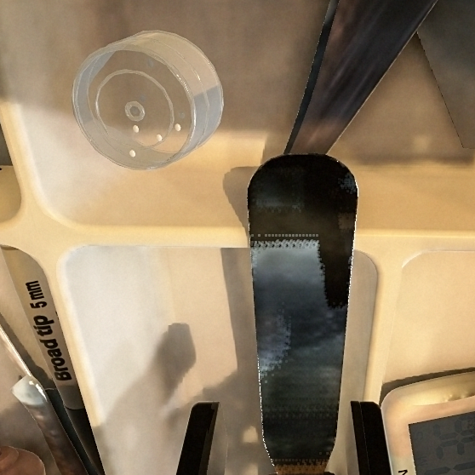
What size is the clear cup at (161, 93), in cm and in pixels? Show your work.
Real size ~ 4.3 cm
Opposite edges: (81, 131), (215, 69)
Apparent size = sqrt((215 - 81)**2 + (131 - 69)**2) = 148 px
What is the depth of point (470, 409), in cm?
17.6
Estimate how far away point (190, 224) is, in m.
0.11
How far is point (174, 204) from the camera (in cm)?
11.8
